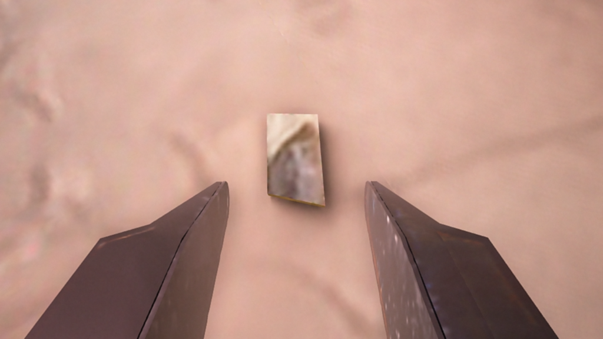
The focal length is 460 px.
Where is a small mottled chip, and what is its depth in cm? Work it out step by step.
Position in the image: (292, 178)
Edges: (295, 114), (296, 201)
Size in the image = sqrt((296 - 295)^2 + (201 - 114)^2) = 87 px
Real size: about 2.2 cm
Depth = focal length * real size / size in the image = 460 * 2.2 / 87 = 11.6 cm
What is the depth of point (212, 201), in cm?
7.9
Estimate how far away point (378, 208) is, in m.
0.08
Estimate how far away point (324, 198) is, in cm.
11.4
